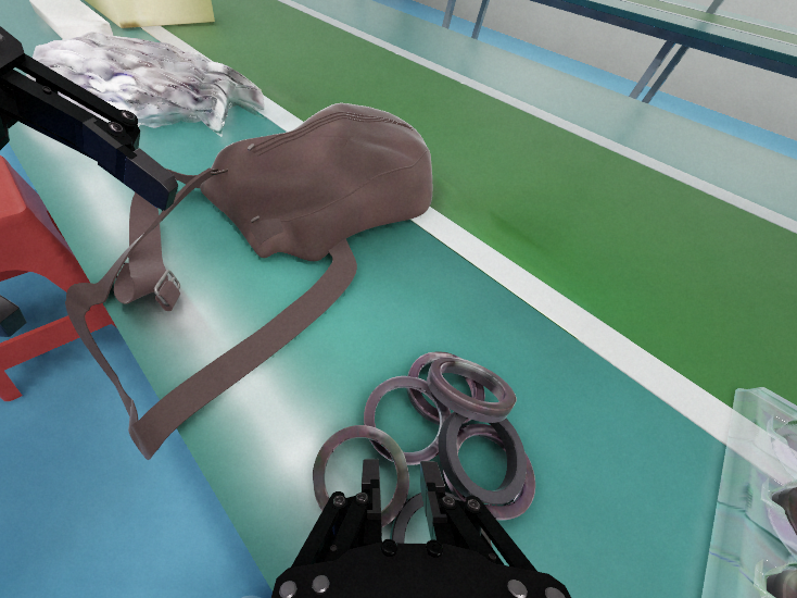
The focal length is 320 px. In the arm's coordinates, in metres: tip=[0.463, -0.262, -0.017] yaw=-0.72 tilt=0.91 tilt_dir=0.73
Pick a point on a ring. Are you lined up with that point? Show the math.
Ring: at (395, 452)
Going straight down, the gripper lands at: (384, 485)
Gap right in the image ≈ 0.003 m
Gap up in the image ≈ 0.013 m
Image right, in the arm's axes = (cos(yaw), sin(yaw)) = (cos(-0.72), sin(-0.72)) = (0.752, -0.659)
Image up, in the arm's axes = (-sin(yaw), cos(yaw)) = (0.659, 0.752)
Move = gap right × image right + gap up × image up = 0.003 × (0.752, -0.659) + 0.013 × (0.659, 0.752) = (0.011, 0.008) m
Target = tip + move = (0.463, -0.262) + (0.011, 0.008) = (0.474, -0.254) m
Distance to move = √(0.011² + 0.008²) = 0.014 m
Lined up (within 0.02 m)? 0.014 < 0.02, so yes
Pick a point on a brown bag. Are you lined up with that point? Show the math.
Brown bag: at (337, 200)
Going straight down, the gripper lands at: (384, 485)
Gap right in the image ≈ -0.048 m
Gap up in the image ≈ 0.236 m
Image right, in the arm's axes = (cos(yaw), sin(yaw)) = (cos(-0.72), sin(-0.72)) = (0.752, -0.659)
Image up, in the arm's axes = (-sin(yaw), cos(yaw)) = (0.659, 0.752)
Move = gap right × image right + gap up × image up = -0.048 × (0.752, -0.659) + 0.236 × (0.659, 0.752) = (0.119, 0.209) m
Target = tip + move = (0.463, -0.262) + (0.119, 0.209) = (0.582, -0.053) m
Distance to move = √(0.119² + 0.209²) = 0.241 m
Lined up (within 0.02 m)? 0.241 ≥ 0.02, so no
